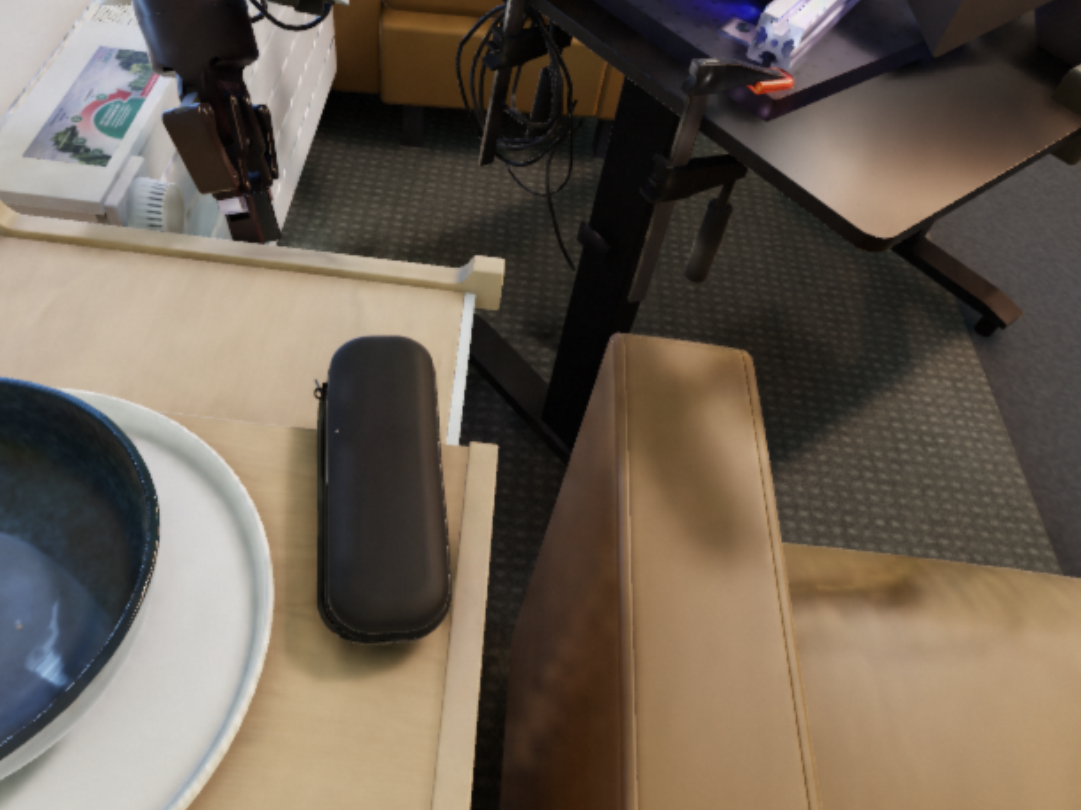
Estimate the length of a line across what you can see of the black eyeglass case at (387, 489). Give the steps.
Real size ≈ 6.6 cm
Opposite edges: (317, 491), (444, 488)
Size in pixels = √((444 - 317)² + (491 - 488)²) = 127 px
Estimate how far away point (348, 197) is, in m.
1.71
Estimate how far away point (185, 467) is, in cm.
41.8
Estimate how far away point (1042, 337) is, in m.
1.73
